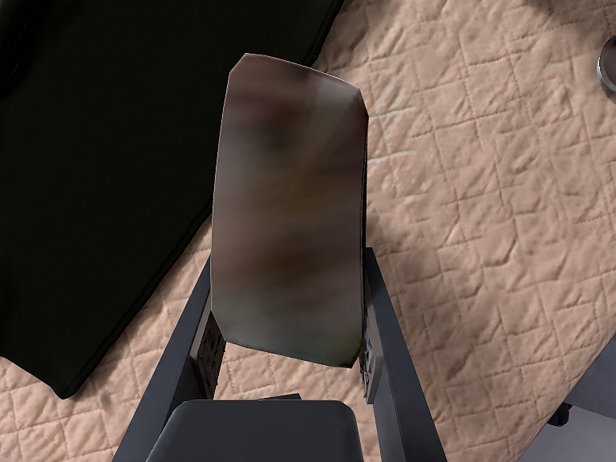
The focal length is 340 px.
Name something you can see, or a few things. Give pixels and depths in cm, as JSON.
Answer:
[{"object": "dark brown box", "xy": [292, 190], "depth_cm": 10.0}]

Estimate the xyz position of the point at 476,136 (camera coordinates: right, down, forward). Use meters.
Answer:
(0.122, -0.068, 0.243)

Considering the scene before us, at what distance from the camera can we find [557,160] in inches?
9.60

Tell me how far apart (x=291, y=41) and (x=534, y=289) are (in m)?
0.25

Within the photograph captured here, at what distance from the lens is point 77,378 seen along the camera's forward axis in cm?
23.7

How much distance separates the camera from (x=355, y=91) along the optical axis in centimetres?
10.1

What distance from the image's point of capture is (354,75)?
9.65 inches

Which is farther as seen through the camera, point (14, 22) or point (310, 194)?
point (14, 22)

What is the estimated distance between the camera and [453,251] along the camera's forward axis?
0.25 m

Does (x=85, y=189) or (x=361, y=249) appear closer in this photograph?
(x=361, y=249)

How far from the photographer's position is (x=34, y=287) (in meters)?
0.24

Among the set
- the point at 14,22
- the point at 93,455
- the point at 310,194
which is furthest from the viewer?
the point at 93,455

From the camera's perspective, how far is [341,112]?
0.10m

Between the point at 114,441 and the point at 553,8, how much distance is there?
0.45m

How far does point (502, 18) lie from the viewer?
0.801 ft

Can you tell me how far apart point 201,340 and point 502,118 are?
250 millimetres

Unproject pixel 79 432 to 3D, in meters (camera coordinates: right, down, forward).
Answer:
(-0.168, 0.148, 0.247)

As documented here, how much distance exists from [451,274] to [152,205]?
0.22 metres
